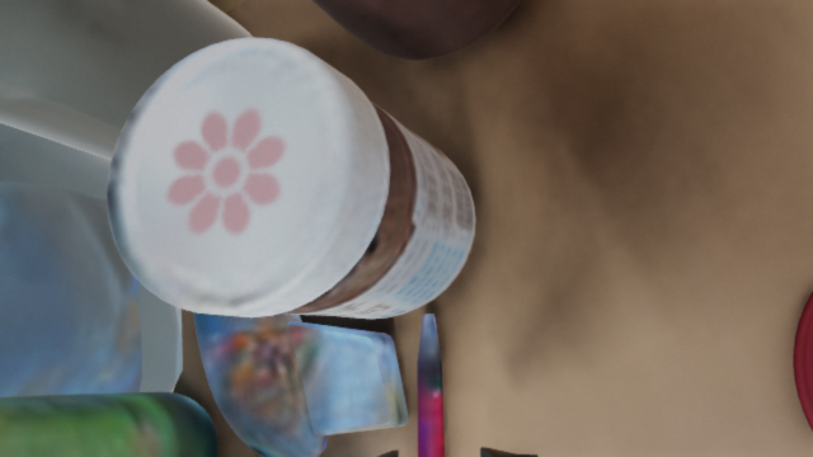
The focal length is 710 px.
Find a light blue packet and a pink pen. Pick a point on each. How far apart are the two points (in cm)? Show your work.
Light blue packet: at (361, 362), depth ≈ 26.9 cm
Pink pen: at (430, 381), depth ≈ 26.3 cm
Offset in the image plane ≈ 2.6 cm
Depth offset = 26.9 − 26.3 = 0.6 cm
Straight-line distance = √(offset in the image plane² + depth offset²) = √(2.6² + 0.6²) = 2.7 cm
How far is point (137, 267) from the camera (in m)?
0.203
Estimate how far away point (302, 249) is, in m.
0.182
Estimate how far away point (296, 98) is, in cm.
19.2
